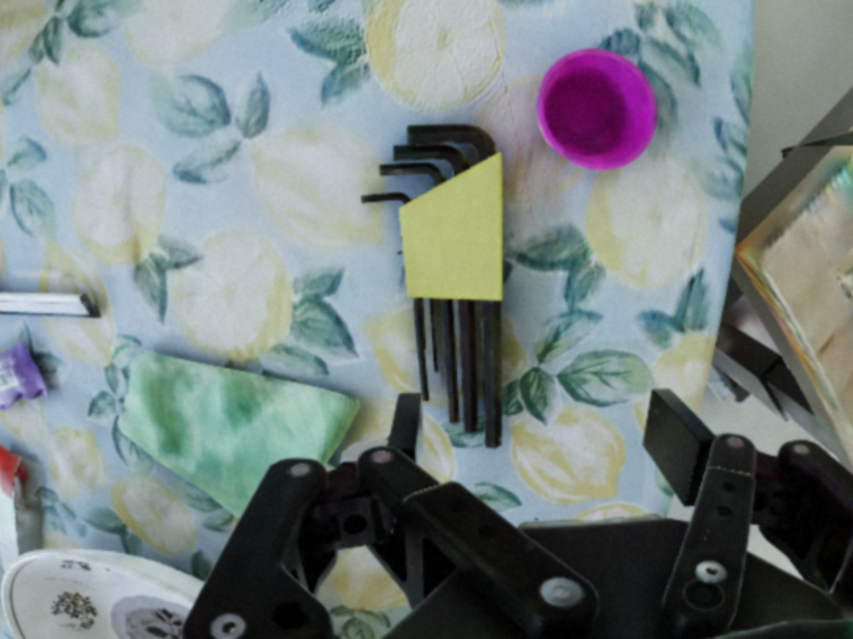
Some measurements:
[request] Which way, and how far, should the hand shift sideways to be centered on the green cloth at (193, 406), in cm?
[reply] 18.5 centimetres left
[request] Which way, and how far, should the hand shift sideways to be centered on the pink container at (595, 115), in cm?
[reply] 4.9 centimetres right
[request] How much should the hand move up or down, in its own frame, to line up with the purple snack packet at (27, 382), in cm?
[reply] 4.3 centimetres down
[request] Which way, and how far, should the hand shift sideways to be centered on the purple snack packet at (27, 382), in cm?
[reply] 33.5 centimetres left
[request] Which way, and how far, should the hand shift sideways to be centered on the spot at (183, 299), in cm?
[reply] 18.8 centimetres left
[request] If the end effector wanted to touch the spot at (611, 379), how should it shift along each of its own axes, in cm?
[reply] 6.9 centimetres right, then 4.0 centimetres down, then 12.2 centimetres forward
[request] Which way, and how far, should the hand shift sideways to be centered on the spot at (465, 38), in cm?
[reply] 1.9 centimetres left
